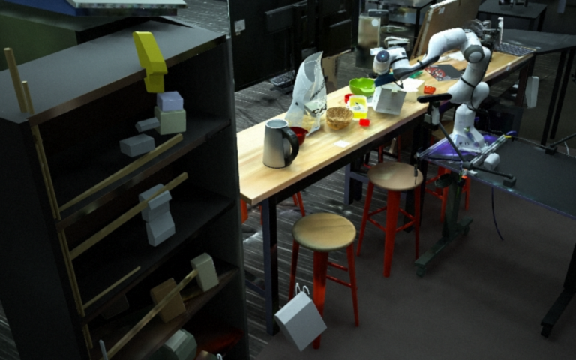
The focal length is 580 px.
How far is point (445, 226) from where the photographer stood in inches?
151.41

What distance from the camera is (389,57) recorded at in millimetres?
3124

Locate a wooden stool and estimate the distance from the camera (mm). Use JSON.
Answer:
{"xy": [321, 232], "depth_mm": 3043}

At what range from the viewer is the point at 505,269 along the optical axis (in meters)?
3.780

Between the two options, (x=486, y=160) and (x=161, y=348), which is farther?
(x=486, y=160)

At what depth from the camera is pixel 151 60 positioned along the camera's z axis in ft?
5.980

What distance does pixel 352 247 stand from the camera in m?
3.078

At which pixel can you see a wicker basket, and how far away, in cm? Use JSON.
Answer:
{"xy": [336, 115], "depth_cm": 347.3}

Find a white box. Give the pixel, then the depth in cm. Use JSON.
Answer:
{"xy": [391, 102], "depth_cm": 350.6}

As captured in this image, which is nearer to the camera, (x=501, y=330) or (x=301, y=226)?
(x=301, y=226)

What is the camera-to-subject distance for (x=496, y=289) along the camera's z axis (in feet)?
11.852

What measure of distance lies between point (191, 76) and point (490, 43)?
2823mm

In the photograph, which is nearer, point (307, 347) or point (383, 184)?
point (307, 347)

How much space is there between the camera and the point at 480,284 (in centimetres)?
365.6

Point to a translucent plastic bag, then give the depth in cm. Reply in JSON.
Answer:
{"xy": [312, 88], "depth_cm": 314.4}

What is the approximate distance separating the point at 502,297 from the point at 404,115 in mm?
1257

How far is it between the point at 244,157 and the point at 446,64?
203.2cm

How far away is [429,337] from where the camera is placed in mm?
3278

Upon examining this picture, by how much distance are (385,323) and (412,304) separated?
0.800 feet

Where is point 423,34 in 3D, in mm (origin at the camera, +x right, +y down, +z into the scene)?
(1034, -1114, 4463)

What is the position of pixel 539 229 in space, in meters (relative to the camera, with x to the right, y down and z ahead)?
(1.793, 0.350, 4.163)

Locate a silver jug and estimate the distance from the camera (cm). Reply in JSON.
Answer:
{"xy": [277, 139], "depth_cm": 292.1}

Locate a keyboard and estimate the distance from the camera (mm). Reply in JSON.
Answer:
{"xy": [518, 53], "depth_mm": 4484}
